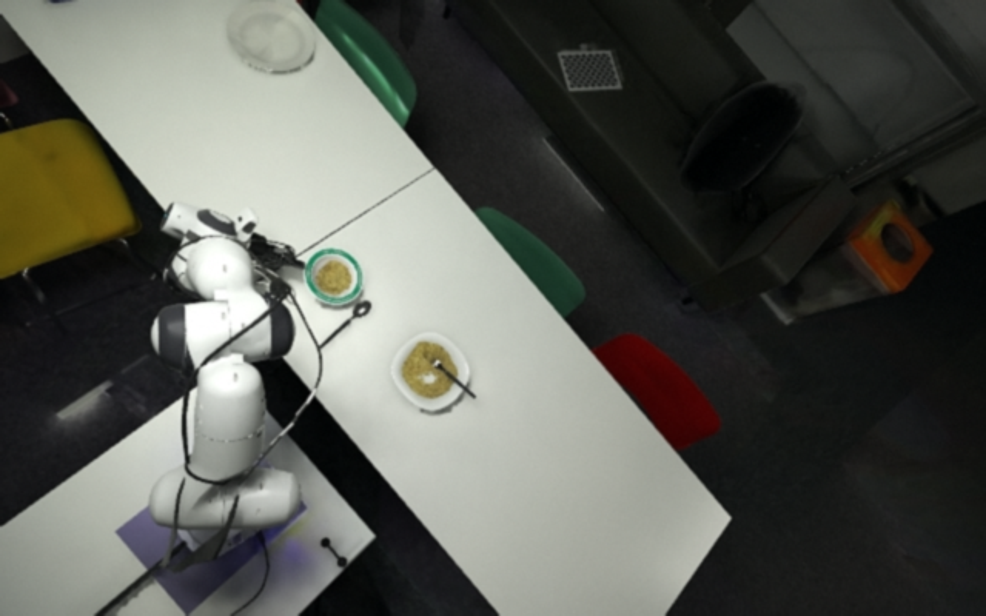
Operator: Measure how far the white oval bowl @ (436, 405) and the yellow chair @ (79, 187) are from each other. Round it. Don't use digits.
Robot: One hundred thirty-one centimetres.
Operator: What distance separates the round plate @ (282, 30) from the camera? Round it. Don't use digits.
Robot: One hundred seventy-seven centimetres.
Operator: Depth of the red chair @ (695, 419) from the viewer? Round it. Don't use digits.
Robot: One hundred ninety-two centimetres.
